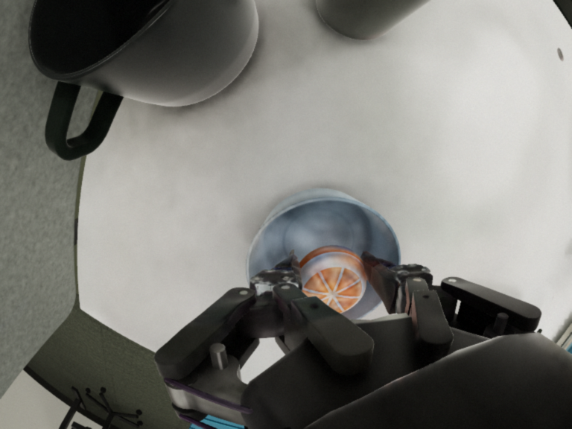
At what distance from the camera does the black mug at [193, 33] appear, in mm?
81 mm

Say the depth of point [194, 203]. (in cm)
21.0 cm

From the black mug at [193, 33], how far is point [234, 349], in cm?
13.5 cm

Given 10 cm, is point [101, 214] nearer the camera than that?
No

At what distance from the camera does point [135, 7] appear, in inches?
5.0 in

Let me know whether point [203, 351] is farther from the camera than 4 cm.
Yes

